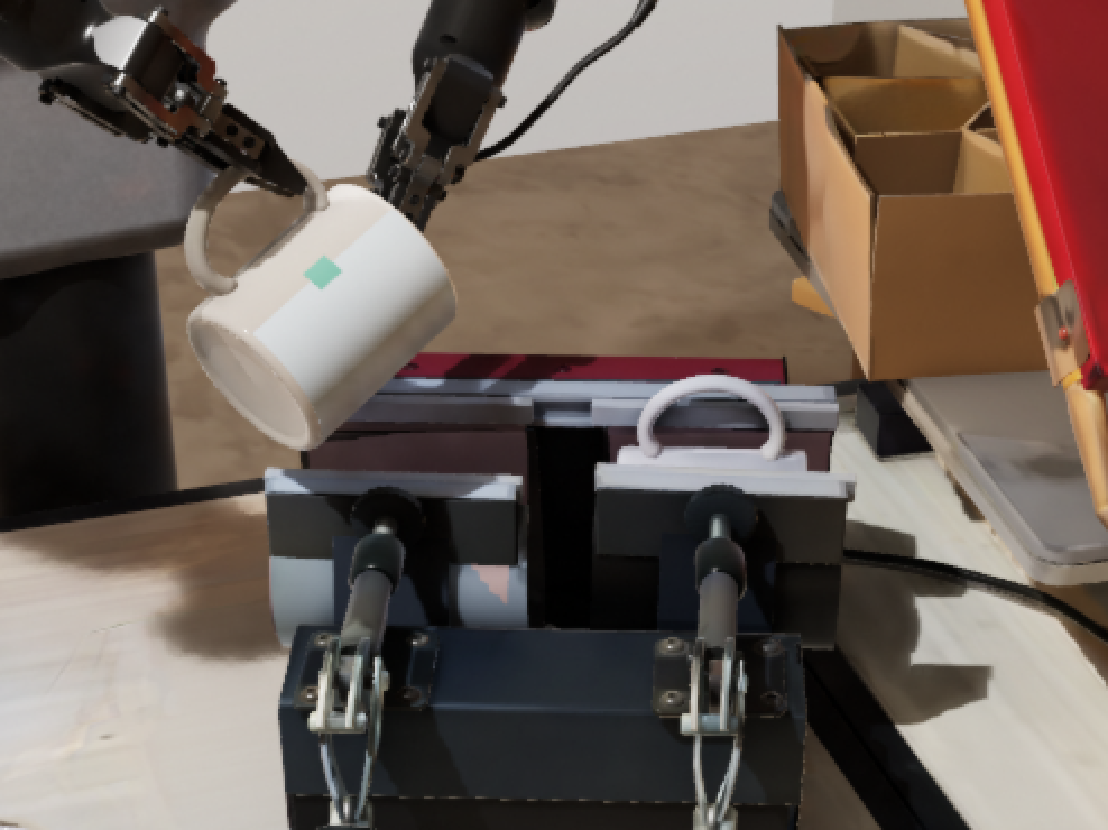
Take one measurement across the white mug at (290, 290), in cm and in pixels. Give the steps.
Physical size ~ 11.9 cm
Endpoints: (204, 371), (385, 201)
Apparent size = sqrt((385 - 204)**2 + (371 - 201)**2) = 248 px
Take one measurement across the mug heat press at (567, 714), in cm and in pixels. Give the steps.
Physical size ~ 23.7 cm
Endpoints: (278, 714), (807, 714)
Apparent size = 807 - 278 = 529 px
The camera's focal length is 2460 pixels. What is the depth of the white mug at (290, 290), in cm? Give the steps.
Depth = focal length * physical size / apparent size = 2460 * 11.9 / 248 = 118.0 cm
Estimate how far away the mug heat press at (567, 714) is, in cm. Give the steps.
Depth = focal length * physical size / apparent size = 2460 * 23.7 / 529 = 110.2 cm
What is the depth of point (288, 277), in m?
1.112
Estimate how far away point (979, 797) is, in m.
1.234
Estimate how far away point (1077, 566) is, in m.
1.206
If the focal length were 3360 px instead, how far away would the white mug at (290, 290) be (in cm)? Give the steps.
Depth = focal length * physical size / apparent size = 3360 * 11.9 / 248 = 161.2 cm
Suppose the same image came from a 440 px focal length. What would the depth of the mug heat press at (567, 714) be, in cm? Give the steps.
Depth = focal length * physical size / apparent size = 440 * 23.7 / 529 = 19.7 cm
